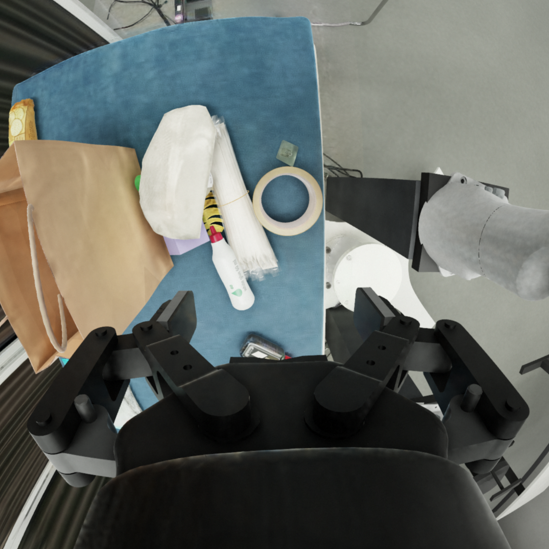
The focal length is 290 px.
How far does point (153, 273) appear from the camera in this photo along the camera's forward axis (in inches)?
14.94

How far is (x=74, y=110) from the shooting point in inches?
14.03

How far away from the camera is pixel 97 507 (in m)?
0.024

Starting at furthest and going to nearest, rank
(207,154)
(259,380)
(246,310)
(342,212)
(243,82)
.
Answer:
1. (342,212)
2. (246,310)
3. (243,82)
4. (207,154)
5. (259,380)

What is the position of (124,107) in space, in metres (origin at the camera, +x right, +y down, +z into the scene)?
(-0.245, -0.270, 0.366)

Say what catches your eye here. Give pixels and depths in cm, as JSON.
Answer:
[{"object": "yellow tape roll", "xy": [312, 207], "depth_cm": 40.0}, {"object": "straws", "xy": [247, 236], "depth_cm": 41.2}, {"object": "white bottle", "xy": [233, 279], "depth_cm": 43.0}]

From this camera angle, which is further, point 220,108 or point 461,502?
point 220,108

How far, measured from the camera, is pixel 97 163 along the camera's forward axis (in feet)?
0.912

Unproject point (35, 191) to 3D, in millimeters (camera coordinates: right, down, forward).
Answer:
(-199, -67, 173)

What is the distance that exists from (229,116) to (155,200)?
16.9cm

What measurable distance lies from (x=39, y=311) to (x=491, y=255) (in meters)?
0.534

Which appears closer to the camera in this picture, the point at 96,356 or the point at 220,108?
the point at 96,356

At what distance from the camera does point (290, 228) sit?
39.6 centimetres

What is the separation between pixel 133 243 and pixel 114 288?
0.258ft

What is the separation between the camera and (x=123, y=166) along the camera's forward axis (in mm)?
355

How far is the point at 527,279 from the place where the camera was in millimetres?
225

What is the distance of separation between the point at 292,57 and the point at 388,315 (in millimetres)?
428

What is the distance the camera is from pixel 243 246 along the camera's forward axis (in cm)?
41.8
